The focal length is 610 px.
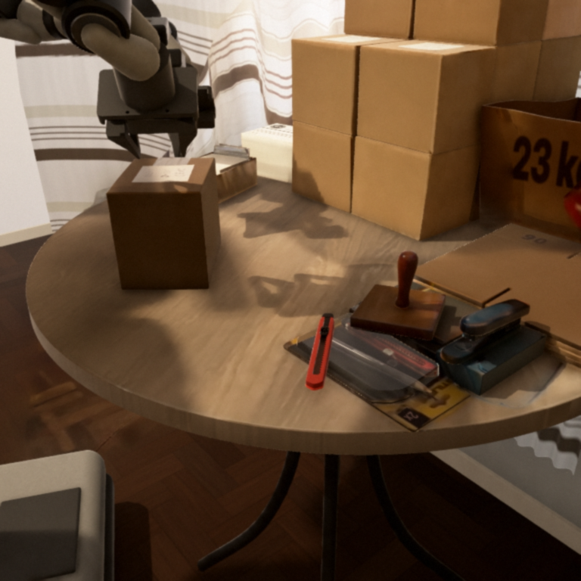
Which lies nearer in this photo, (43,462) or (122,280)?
(122,280)

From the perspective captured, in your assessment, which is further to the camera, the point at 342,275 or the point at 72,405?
the point at 72,405

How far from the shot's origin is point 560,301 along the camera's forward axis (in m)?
0.670

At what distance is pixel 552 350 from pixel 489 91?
41.2 cm

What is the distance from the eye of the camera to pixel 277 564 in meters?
1.293

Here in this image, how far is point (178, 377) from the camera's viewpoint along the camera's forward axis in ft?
1.967

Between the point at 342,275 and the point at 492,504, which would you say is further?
the point at 492,504

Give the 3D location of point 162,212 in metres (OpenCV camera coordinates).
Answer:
(-0.151, -0.091, 0.716)

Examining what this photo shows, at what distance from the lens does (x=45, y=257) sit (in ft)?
2.817

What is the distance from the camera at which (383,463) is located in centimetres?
155.4

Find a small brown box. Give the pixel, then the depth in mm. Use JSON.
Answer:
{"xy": [175, 234], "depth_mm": 729}

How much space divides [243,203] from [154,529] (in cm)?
79.9

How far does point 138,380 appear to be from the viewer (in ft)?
1.956

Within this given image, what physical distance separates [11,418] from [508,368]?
1.548m

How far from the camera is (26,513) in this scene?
1.157 meters

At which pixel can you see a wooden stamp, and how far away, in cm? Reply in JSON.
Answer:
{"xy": [381, 301], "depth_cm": 66.0}

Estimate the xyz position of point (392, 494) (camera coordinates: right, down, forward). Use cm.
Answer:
(24.4, 48.8, 146.2)

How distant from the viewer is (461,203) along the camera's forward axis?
2.999 ft

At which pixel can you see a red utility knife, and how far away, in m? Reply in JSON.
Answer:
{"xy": [319, 347], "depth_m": 0.612}

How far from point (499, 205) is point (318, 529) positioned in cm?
85.3
